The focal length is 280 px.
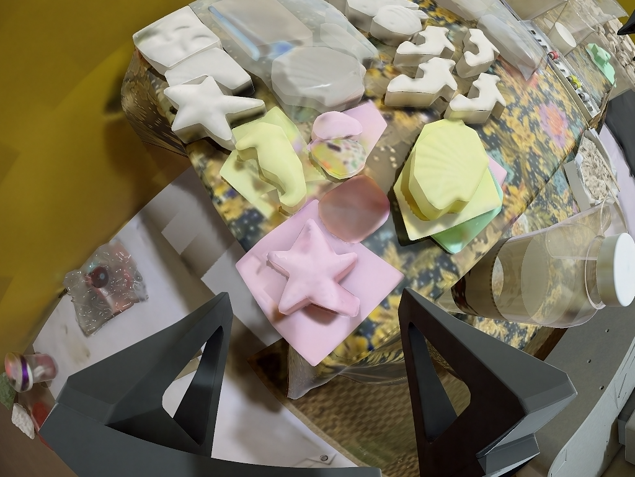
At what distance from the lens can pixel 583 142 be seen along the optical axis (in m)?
0.322

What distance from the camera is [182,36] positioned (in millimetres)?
177

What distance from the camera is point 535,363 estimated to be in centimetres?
4.7

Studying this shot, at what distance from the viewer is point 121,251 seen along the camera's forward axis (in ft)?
1.528

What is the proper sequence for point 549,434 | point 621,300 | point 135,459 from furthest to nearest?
point 549,434, point 621,300, point 135,459

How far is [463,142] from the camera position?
15.0 centimetres

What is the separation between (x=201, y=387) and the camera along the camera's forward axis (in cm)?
8.7

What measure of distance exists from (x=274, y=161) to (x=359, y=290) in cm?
9.9

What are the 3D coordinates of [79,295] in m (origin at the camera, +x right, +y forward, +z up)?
(-0.497, 0.415, -0.120)

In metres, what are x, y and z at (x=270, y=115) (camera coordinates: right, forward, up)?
(-0.035, 0.188, 0.091)

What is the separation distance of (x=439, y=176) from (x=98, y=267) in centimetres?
59.5

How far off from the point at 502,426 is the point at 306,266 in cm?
12.4

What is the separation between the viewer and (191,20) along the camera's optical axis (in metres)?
0.184

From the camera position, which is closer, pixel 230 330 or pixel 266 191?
pixel 230 330

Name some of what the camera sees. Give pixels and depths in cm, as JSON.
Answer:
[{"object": "pink starfish", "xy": [333, 294], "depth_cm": 15.7}, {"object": "white plaster starfish", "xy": [217, 105], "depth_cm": 17.0}]

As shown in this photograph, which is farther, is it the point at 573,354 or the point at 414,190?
the point at 573,354

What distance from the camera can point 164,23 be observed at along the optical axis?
0.181 metres

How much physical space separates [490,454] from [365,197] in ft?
0.527
